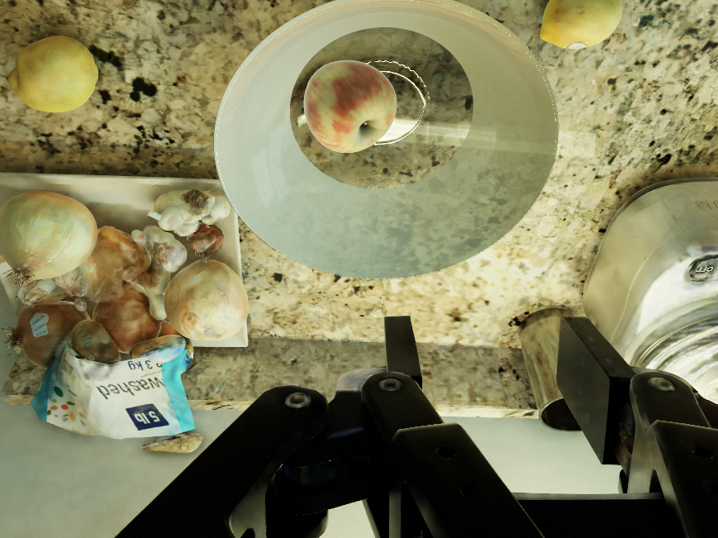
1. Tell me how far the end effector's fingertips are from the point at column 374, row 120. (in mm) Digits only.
380
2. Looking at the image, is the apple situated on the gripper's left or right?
left
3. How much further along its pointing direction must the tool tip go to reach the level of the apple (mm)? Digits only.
355
